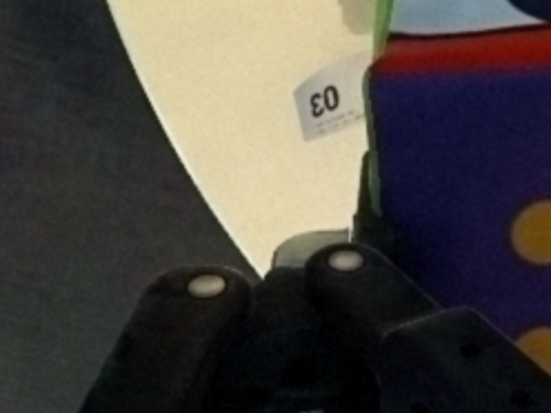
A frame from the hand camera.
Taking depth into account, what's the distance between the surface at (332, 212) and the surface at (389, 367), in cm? Best guess: 33.8 cm.
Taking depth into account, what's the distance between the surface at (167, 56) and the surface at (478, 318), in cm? Best guess: 32.7 cm.
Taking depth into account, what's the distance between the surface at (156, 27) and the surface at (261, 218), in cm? Best guess: 10.6 cm.
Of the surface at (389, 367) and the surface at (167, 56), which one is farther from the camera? The surface at (167, 56) is farther.
